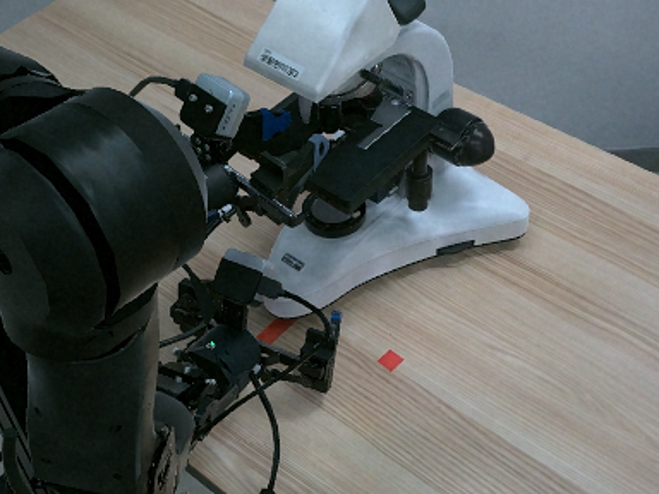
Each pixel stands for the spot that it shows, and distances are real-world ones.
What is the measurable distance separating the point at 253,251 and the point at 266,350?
18.8 centimetres

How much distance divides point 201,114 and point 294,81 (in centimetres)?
8.4

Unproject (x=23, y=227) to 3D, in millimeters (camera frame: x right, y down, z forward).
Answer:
(-130, -8, 424)

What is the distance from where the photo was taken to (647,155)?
2.14m

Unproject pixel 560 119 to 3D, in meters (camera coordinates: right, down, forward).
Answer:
(0.479, -0.265, 2.073)

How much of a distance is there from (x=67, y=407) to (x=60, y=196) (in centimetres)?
14.9

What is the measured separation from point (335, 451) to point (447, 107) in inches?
14.26

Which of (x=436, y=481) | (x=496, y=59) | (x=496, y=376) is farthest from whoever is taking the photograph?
(x=496, y=59)

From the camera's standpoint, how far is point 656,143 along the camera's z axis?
83.62 inches

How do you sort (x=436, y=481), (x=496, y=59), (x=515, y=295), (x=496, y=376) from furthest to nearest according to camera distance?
(x=496, y=59) > (x=515, y=295) > (x=496, y=376) > (x=436, y=481)

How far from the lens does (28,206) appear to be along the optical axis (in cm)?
42.3

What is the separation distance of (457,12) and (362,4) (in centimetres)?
112.3

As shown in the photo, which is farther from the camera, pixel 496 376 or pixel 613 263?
pixel 613 263

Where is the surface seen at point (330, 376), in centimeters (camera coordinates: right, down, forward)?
(0.1, 12.1, 93.0)

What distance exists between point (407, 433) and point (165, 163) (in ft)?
1.77

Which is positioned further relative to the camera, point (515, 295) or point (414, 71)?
point (515, 295)

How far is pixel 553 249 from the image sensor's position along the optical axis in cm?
107.5

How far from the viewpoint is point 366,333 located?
100.9cm

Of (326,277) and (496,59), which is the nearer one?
(326,277)

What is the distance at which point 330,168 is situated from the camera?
35.43 inches

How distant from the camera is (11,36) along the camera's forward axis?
4.562 ft

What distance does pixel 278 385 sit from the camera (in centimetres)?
97.1

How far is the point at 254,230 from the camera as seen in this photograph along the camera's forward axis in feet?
3.66
